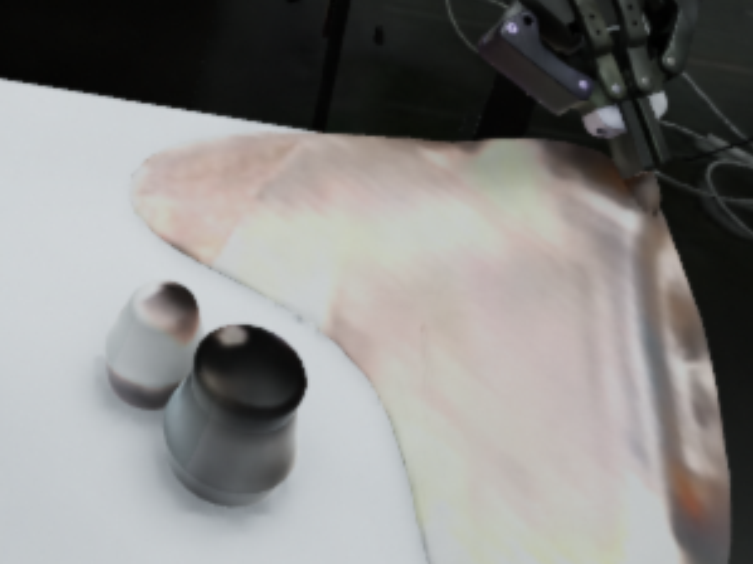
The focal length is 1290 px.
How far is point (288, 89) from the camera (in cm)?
185.7
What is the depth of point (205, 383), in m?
0.509
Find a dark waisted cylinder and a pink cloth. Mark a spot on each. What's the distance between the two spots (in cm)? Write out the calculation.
Dark waisted cylinder: at (240, 451), depth ≈ 51.8 cm
Pink cloth: at (532, 326), depth ≈ 63.7 cm
Difference across the image ≈ 15.4 cm
Depth difference = 63.7 - 51.8 = 11.9 cm
Distance = √(difference across the image² + depth difference²) = √(15.4² + 11.9²) = 19.5 cm
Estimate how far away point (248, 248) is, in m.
0.654
